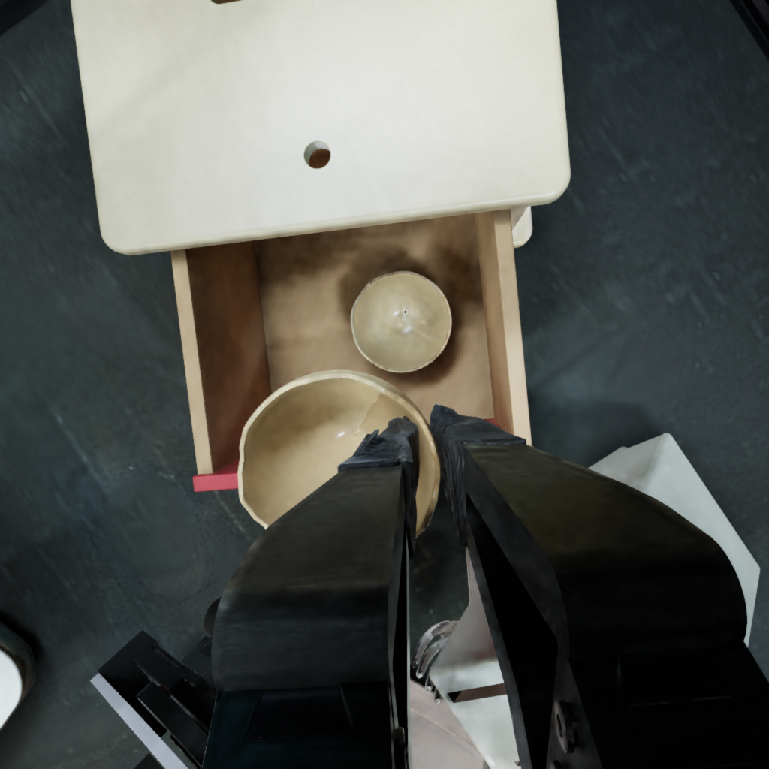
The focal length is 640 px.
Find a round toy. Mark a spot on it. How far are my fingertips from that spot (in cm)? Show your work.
Where the fingertips would meet: pixel (421, 421), depth ≈ 14.7 cm
Round toy: pixel (401, 315), depth ≈ 29.8 cm
Forward = object depth − fingertip depth = 29.8 − 14.7 = 15.1 cm
Right of the fingertips ≈ -0.1 cm
Down from the fingertips ≈ -4.0 cm
Distance = √(forward² + right² + down²) = √(15.1² + (-0.1)² + (-4.0)²) = 15.6 cm
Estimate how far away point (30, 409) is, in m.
0.34
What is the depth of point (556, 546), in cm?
7.5
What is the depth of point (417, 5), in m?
0.19
